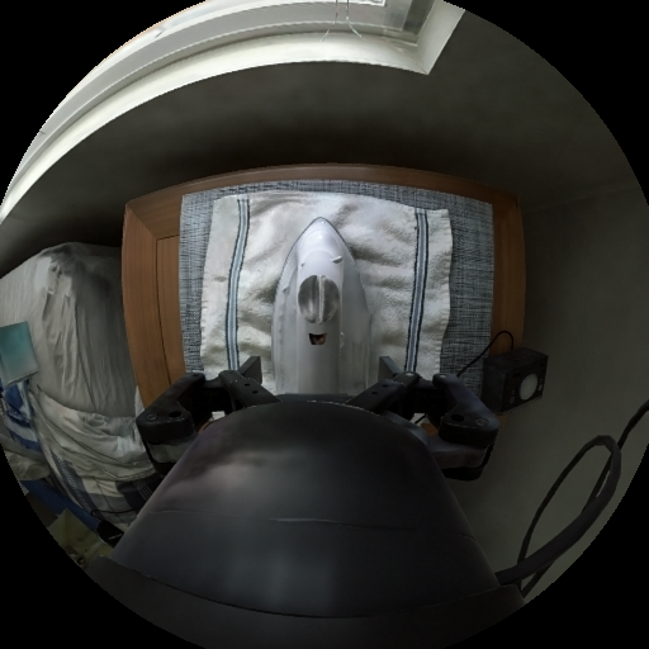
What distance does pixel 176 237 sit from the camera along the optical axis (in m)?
0.269

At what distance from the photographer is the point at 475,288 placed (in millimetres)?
283

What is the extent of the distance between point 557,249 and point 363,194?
56.2 cm

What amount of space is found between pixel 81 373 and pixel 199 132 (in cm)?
55.7

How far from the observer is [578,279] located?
0.320 m

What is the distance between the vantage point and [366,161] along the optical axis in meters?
0.368

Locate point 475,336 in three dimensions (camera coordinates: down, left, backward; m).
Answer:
(0.017, -0.218, -0.294)

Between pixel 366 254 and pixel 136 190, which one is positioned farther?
pixel 136 190

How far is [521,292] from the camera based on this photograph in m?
0.283

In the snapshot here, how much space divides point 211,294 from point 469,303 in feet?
1.133

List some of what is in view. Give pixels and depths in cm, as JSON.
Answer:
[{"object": "white clothes iron", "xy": [309, 322], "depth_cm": 15.6}, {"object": "black alarm clock", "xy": [526, 382], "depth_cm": 23.4}, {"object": "gray placemat", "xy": [456, 350], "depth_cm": 29.7}]

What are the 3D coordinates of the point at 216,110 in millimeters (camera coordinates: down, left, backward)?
(-275, 140, -195)

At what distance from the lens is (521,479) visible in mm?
434

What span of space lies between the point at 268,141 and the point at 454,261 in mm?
336

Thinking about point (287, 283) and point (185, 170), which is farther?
point (185, 170)

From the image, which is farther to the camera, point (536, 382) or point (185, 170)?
point (185, 170)

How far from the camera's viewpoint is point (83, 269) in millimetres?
344

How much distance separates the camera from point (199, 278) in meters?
0.278
